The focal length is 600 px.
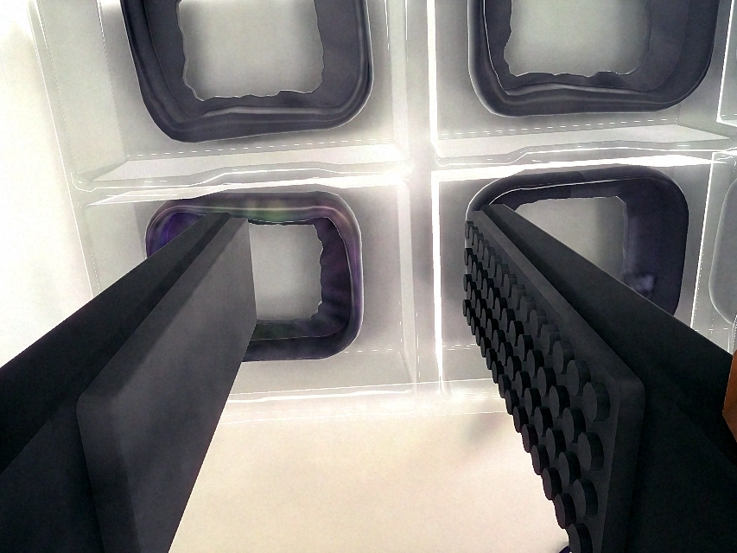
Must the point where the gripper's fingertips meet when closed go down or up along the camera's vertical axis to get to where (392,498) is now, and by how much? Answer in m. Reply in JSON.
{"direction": "down", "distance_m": 0.073}

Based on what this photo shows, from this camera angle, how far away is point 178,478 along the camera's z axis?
61 millimetres

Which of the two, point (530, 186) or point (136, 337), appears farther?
point (530, 186)

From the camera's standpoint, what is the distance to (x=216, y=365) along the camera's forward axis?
0.259 ft

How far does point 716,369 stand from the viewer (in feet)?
0.154

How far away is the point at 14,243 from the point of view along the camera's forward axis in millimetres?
163

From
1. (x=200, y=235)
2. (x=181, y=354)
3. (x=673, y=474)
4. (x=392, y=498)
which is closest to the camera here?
(x=673, y=474)

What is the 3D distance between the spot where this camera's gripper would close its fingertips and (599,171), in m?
0.075

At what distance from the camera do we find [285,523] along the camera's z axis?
0.643 feet

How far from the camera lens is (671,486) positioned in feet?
0.141

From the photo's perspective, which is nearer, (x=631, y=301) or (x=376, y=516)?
(x=631, y=301)

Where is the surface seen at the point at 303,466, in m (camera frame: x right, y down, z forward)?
(-0.020, 0.060, 0.189)

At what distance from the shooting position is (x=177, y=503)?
0.199ft

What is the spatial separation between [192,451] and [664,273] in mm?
137

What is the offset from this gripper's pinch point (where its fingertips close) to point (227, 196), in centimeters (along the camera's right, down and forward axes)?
(-3.3, -1.8, 3.8)

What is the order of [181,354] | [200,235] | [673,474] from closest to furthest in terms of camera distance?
[673,474] → [181,354] → [200,235]

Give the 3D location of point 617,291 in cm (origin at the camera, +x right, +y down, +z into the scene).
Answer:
(2.6, 0.2, 6.3)

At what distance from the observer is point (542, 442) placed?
67mm

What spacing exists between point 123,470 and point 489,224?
0.216 ft

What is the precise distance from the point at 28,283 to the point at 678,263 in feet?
0.573

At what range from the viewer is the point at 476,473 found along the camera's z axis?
0.628ft

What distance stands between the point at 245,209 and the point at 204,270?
7.0 cm

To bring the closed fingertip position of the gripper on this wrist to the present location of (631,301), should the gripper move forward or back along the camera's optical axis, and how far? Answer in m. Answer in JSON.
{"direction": "back", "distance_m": 0.048}

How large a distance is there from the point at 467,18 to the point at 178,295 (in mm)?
106

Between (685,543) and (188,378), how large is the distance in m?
0.049

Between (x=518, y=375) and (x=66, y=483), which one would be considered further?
(x=518, y=375)

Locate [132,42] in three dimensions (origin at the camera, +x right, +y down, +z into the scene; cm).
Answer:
(-5.2, -5.2, 13.2)
